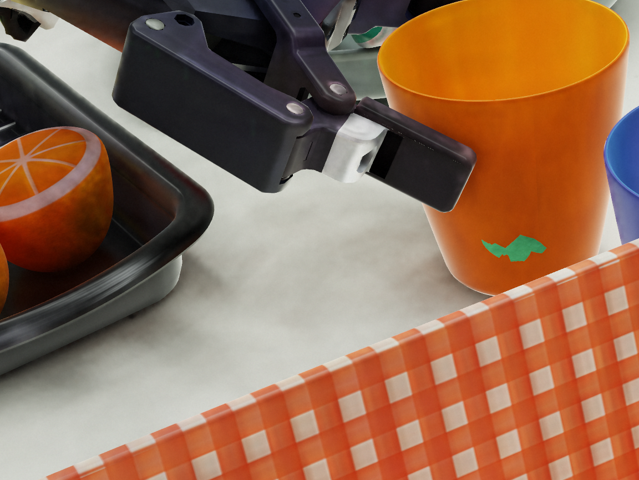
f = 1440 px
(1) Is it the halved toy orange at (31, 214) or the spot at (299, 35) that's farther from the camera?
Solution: the halved toy orange at (31, 214)
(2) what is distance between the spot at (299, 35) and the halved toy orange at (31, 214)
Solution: roughly 0.126m
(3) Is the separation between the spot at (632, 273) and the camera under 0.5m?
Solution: yes
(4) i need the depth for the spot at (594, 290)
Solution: roughly 0.307m
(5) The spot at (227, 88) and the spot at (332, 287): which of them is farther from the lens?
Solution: the spot at (332, 287)
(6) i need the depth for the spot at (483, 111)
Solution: roughly 0.419m
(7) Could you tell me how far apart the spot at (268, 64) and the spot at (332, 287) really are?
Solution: roughly 0.087m
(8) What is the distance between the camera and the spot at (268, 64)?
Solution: roughly 0.446m
